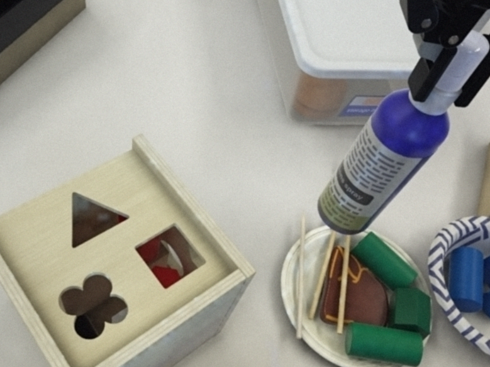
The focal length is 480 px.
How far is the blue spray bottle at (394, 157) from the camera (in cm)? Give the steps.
Real size ≈ 4.7 cm
Endpoints: (360, 132), (416, 173)
Apparent size = √((416 − 360)² + (173 − 132)²) = 69 px
Depth = focal length × real size / apparent size = 480 × 4.7 / 69 = 32.7 cm
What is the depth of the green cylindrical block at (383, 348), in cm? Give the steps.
Real size ≈ 2.9 cm
Endpoints: (381, 361), (387, 327)
Apparent size = √((387 − 381)² + (361 − 327)²) = 35 px
Depth = focal length × real size / apparent size = 480 × 2.9 / 35 = 39.8 cm
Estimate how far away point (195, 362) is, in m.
0.41
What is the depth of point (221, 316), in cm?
36.6
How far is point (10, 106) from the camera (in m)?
0.52
